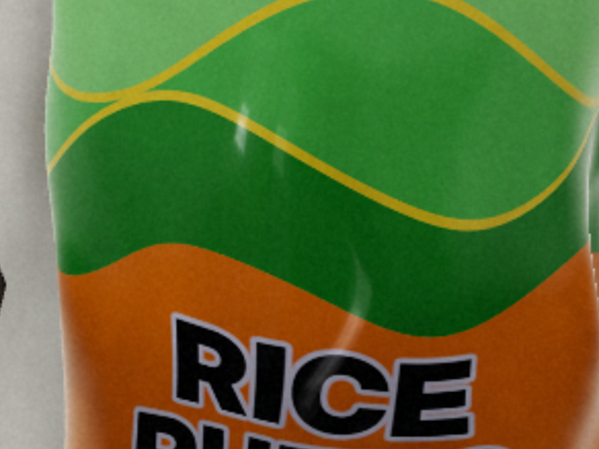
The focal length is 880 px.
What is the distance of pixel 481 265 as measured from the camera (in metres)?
0.101

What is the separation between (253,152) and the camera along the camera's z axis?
0.097 m

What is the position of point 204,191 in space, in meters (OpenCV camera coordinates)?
(-0.011, -0.004, 0.101)

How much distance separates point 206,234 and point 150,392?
0.024 metres

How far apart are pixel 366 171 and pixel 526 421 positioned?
39 millimetres

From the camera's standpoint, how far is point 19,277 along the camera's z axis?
151mm

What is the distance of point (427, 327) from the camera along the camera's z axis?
0.330 feet

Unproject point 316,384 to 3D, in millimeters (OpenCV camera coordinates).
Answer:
(2, 19, 103)

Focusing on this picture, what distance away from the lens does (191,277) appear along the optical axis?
0.105m

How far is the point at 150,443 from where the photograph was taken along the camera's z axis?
0.114 metres

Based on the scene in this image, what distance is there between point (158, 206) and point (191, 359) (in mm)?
19

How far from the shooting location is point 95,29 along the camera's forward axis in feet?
0.354

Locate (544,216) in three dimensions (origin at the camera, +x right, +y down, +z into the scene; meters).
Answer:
(0.029, -0.001, 0.104)

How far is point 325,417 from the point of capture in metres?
0.105

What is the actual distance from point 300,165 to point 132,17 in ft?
0.089

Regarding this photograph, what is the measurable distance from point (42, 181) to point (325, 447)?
0.229 feet

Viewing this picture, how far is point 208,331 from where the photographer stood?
0.106m
